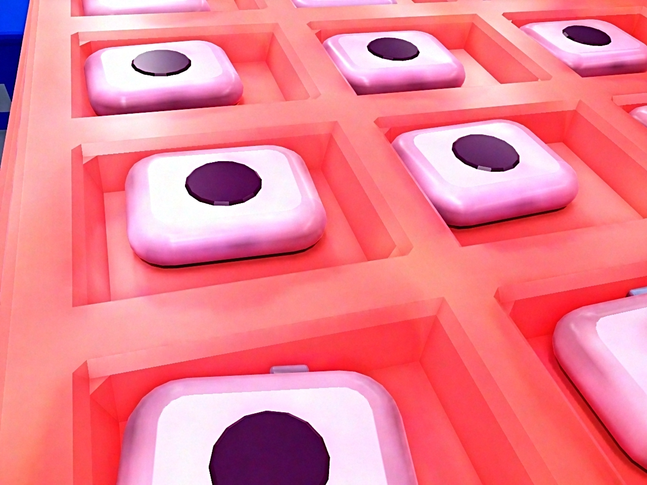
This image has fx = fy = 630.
In this image, the depth of the spot at (x=496, y=398) is roughly 4.3 inches.
The picture puts the watch at (x=186, y=200) at a depth of 5.7 inches.
From the viewpoint of this photo, the spot at (x=227, y=383) is 4.2 inches away.
The additional distance from the camera to the spot at (x=476, y=118), beyond the spot at (x=108, y=388), is 3.1 inches.
